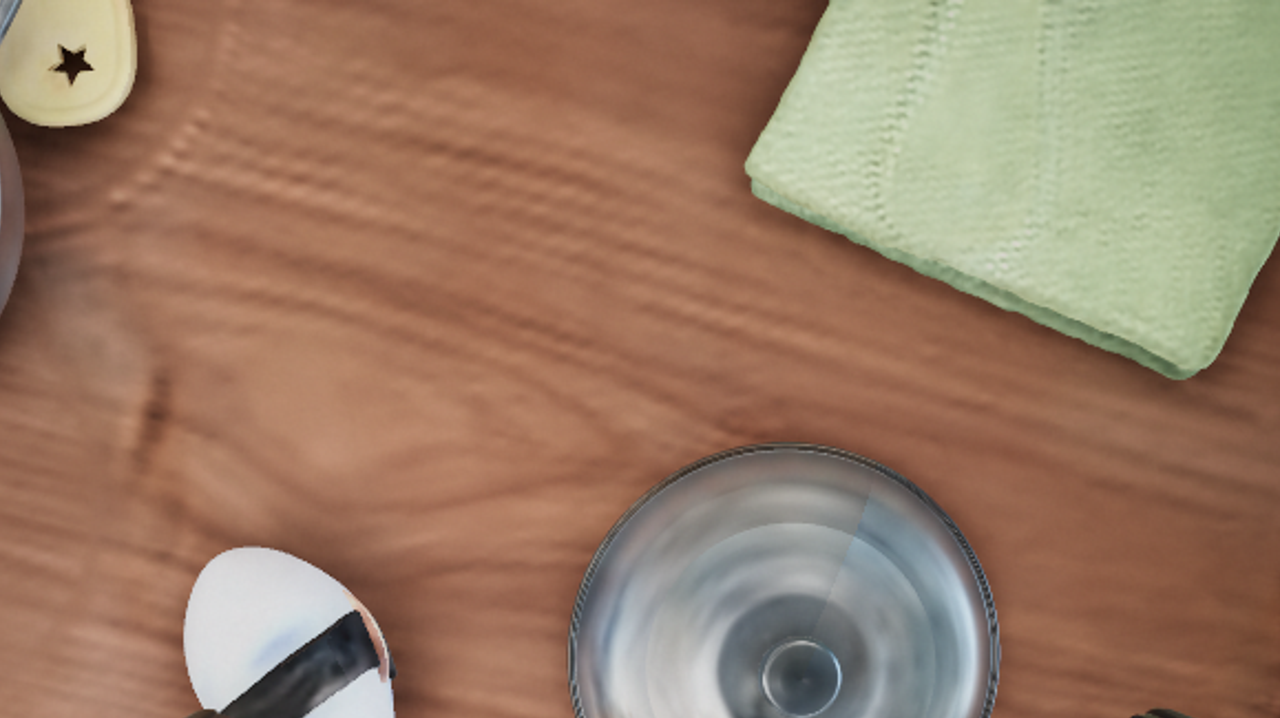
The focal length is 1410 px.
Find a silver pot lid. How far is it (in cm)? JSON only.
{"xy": [858, 626], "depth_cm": 28.8}
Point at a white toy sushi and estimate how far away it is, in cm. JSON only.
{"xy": [266, 602], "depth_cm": 27.2}
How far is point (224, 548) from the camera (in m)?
0.30
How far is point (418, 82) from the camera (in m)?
0.29
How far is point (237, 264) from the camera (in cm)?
29.6
